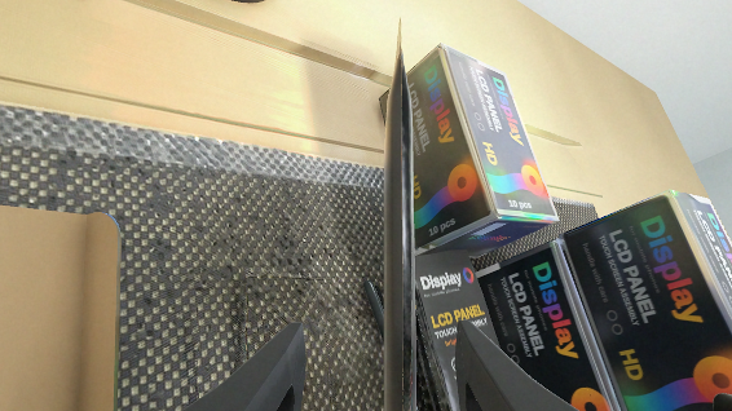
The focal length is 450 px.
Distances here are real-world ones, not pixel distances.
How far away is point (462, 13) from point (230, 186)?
552 mm

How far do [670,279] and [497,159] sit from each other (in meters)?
0.16

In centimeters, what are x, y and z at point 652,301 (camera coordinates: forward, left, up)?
(33.0, -22.1, -7.4)

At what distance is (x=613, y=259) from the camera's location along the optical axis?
14.04 inches

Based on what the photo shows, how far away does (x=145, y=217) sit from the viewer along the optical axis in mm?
297

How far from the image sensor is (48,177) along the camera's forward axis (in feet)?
0.90

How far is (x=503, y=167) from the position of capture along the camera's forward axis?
38.8 cm

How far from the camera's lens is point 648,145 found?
1.09 metres

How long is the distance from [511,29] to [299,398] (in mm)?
870

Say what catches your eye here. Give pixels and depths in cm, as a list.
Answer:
- box [666, 352]: 32.0 cm

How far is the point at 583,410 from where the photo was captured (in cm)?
36.5

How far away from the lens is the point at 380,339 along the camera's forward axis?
364 millimetres

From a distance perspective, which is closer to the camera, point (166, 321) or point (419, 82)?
point (166, 321)

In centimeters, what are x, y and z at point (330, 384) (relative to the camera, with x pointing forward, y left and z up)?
(32.3, 2.4, -12.6)

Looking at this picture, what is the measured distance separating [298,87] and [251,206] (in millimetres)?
149

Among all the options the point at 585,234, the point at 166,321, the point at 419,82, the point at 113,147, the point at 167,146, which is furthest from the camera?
the point at 419,82

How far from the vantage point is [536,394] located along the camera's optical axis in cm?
7.2

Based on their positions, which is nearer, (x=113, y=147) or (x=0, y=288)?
(x=0, y=288)
